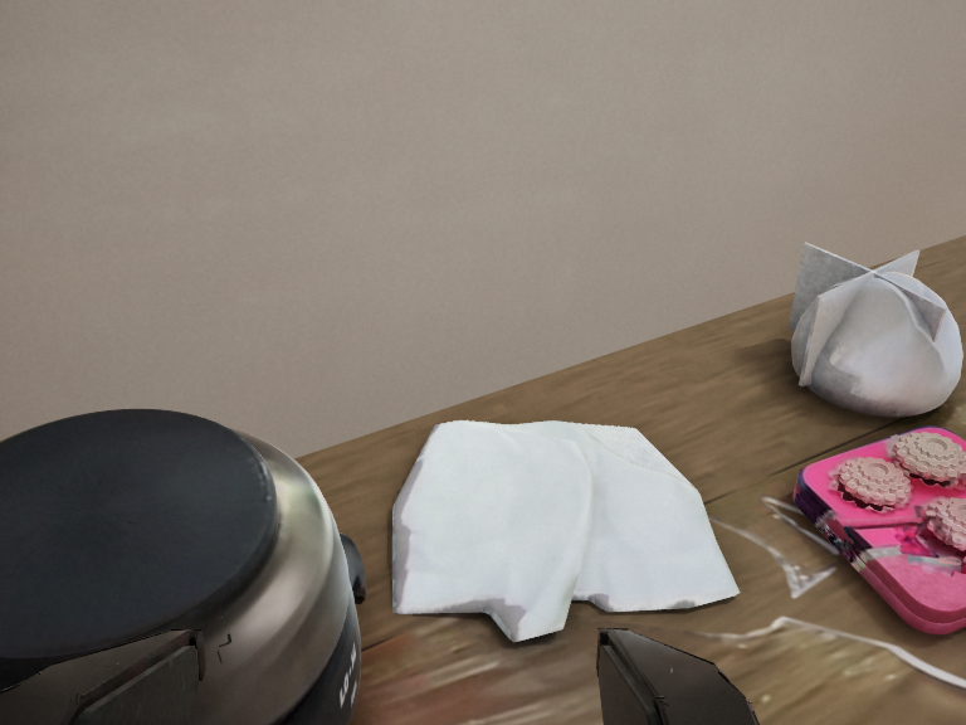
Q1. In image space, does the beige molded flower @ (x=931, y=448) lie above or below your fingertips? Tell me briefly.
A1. The beige molded flower @ (x=931, y=448) appears above the fingertips in the photo.

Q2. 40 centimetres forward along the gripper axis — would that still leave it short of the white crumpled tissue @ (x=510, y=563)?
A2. No

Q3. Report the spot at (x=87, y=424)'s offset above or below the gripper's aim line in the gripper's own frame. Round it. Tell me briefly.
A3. It's 6 centimetres down.

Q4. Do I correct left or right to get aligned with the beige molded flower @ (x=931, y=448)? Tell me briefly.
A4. From what I can see, right.

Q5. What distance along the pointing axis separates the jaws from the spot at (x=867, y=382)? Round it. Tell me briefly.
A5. About 34 centimetres, forward only.

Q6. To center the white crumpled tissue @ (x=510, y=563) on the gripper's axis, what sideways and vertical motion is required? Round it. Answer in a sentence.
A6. Move the gripper 2 centimetres to the right and 12 centimetres down.

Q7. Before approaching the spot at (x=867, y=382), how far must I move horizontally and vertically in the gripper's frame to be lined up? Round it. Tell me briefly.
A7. Move 18 centimetres to the right and 9 centimetres down.

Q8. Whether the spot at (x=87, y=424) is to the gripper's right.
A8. No

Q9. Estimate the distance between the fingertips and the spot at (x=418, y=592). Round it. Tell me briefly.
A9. Close to 26 centimetres.

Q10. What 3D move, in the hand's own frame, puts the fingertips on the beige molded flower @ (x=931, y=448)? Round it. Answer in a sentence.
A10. Move the gripper 19 centimetres to the right, 10 centimetres down and 29 centimetres forward.

